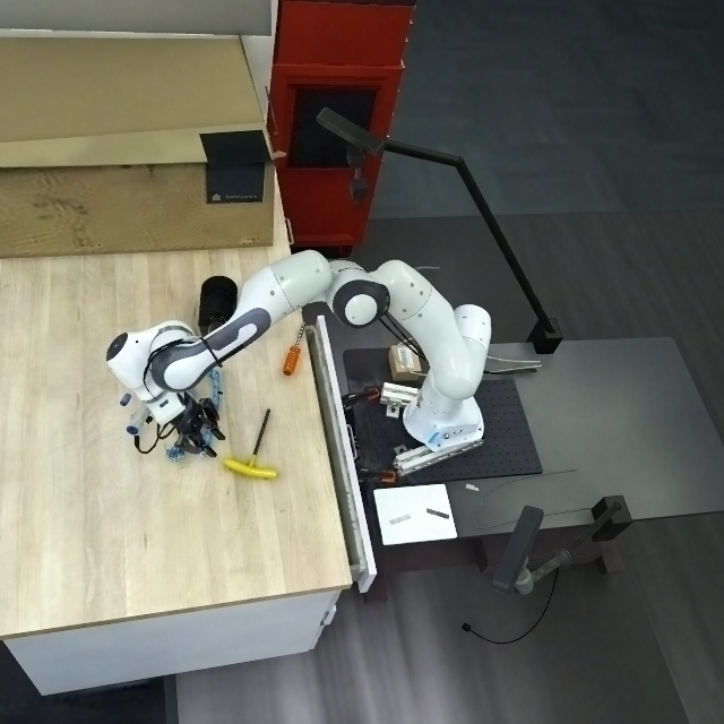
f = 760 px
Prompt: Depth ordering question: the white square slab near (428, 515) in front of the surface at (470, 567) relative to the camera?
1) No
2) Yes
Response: 2

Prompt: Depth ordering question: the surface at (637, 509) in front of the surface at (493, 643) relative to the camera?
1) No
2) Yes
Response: 2

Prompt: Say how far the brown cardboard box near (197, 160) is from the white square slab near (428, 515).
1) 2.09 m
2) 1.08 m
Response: 2

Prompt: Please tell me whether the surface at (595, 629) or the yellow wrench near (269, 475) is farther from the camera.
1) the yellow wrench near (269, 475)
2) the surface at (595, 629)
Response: 2

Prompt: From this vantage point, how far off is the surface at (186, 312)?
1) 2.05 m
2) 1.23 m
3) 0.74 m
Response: 1

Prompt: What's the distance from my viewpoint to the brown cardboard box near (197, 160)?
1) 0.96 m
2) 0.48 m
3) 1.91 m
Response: 3

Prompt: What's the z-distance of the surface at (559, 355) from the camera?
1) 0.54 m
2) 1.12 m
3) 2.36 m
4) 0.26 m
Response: 3

